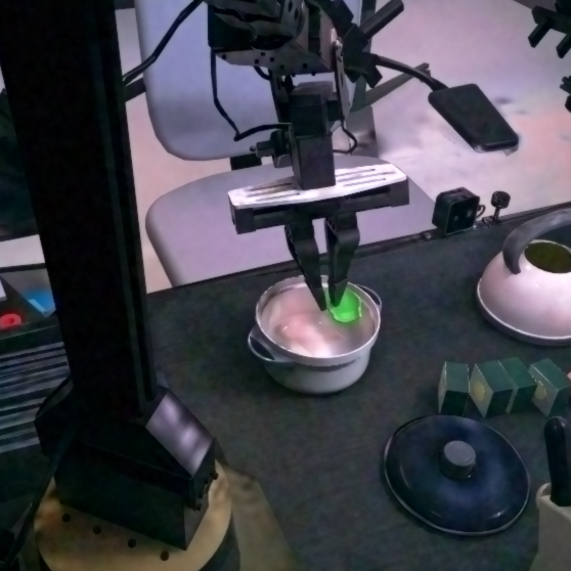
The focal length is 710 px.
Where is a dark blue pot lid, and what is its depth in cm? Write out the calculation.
Location: (480, 480)
Opposite edges: (385, 447), (528, 504)
Apparent size = sqrt((528 - 385)**2 + (504 - 447)**2) = 154 px
True size ~ 12.1 cm
Distance from the camera = focal length * true size / apparent size = 710 * 12.1 / 154 = 55.8 cm
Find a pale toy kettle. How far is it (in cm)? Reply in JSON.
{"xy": [530, 297], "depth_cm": 71.1}
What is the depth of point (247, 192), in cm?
61.0
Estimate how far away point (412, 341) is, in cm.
73.2
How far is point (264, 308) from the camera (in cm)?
69.2
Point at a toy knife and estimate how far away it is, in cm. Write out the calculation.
Location: (559, 484)
Opposite edges: (556, 416), (563, 506)
Apparent size = sqrt((563 - 556)**2 + (506 - 416)**2) = 90 px
True size ~ 5.7 cm
Distance from the camera = focal length * true size / apparent size = 710 * 5.7 / 90 = 45.0 cm
